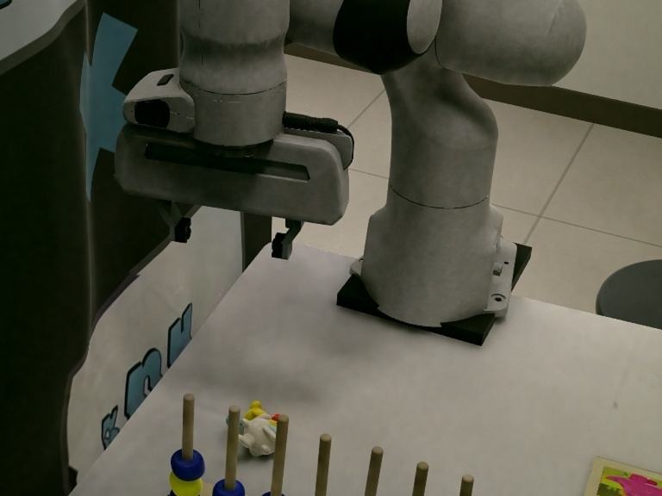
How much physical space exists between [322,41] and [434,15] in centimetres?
9.2

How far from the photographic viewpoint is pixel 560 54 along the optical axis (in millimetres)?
1200

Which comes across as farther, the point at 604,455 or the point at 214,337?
the point at 214,337

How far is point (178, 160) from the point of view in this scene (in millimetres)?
1072

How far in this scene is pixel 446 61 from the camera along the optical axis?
4.103 ft

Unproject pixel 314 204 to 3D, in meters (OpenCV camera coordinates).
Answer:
(-0.014, -0.036, 1.062)

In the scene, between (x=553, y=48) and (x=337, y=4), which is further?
(x=553, y=48)

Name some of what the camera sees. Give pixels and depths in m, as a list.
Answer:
- wooden dinosaur puzzle board [591, 486]: 1.193 m
- blue bead [197, 462]: 1.091 m
- wooden bead counting stand [235, 424]: 1.050 m

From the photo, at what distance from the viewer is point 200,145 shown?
1050 mm

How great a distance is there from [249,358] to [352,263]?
0.197 m

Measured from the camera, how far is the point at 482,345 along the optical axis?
1.381m

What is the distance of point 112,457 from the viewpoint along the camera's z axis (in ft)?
3.894

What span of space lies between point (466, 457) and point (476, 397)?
0.096m

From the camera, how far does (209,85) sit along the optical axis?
0.999 meters

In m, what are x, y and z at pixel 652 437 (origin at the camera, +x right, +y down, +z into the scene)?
(0.320, 0.189, 1.265)

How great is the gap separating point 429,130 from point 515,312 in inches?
10.62

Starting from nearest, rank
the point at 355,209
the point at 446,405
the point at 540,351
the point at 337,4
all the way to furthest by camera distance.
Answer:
the point at 337,4 < the point at 446,405 < the point at 540,351 < the point at 355,209

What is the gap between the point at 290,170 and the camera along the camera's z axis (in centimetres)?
105.4
